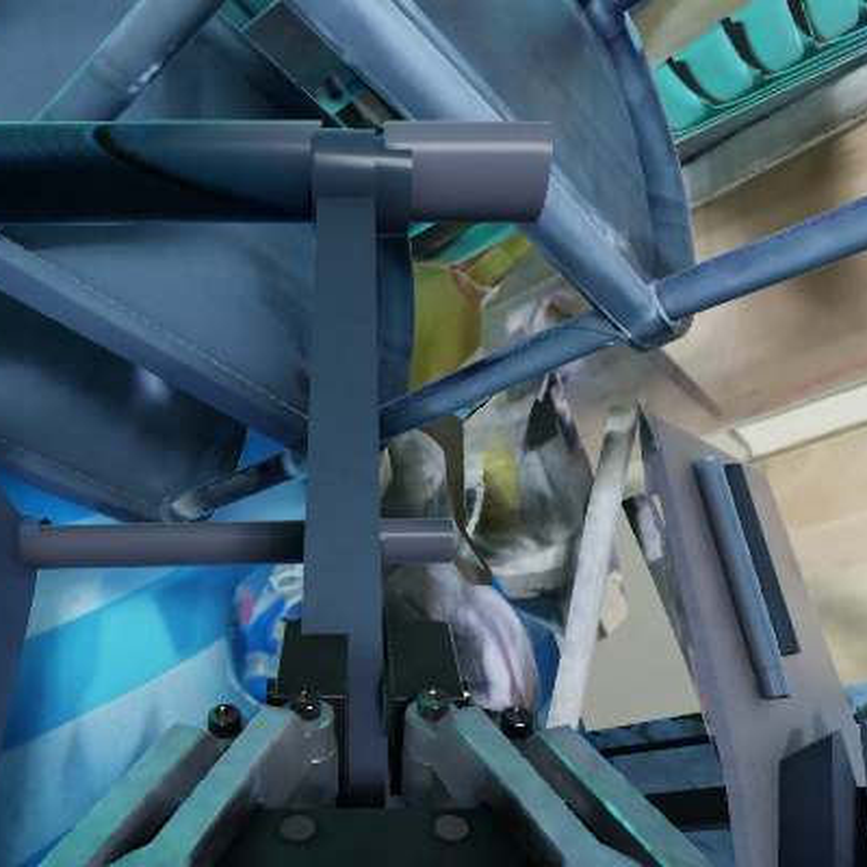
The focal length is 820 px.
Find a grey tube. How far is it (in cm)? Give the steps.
Location: (722, 540)
Opposite edges: (704, 457), (777, 699)
Size in pixels = √((777 − 704)² + (699 − 457)²) = 253 px
Actual size ≈ 20.3 cm
Depth = focal length × actual size ÷ size in pixels = 820 × 20.3 ÷ 253 = 65.8 cm
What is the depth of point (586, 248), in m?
0.411
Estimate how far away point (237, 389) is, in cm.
53.8
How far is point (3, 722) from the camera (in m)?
0.421
